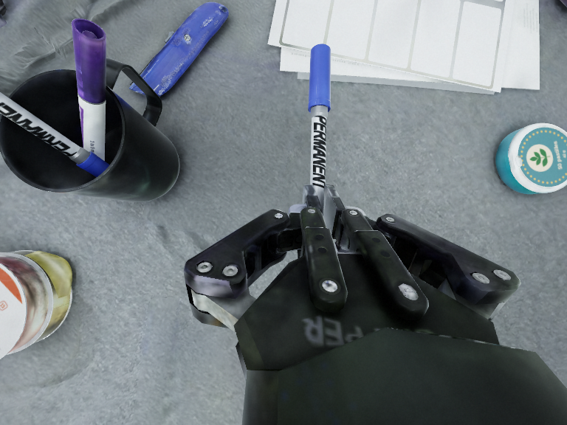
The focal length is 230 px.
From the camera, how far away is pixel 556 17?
28.3 centimetres

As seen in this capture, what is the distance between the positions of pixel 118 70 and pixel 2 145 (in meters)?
0.089

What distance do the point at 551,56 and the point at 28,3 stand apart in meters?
0.602

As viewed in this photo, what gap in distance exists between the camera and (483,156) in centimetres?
27.3

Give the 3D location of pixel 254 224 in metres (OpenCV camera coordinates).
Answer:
(-0.014, 0.006, 0.111)

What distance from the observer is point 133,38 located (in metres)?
0.269

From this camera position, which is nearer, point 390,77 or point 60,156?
point 60,156

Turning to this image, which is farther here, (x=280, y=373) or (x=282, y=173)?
(x=282, y=173)

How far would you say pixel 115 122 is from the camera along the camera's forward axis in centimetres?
22.0

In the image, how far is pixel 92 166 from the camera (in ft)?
0.607

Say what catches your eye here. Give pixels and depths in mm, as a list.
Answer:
- blue box cutter [176,55]: 252 mm
- olive ribbon spool [60,280]: 236 mm
- purple marker [89,114]: 157 mm

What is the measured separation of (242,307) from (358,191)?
0.718ft

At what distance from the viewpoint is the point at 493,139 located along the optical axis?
10.79 inches

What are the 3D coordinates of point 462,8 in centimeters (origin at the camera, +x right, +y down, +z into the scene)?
(21.3, -24.3, 27.4)

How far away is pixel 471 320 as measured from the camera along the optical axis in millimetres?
74

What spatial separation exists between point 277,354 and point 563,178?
0.370m

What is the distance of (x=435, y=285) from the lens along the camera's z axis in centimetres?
10.9
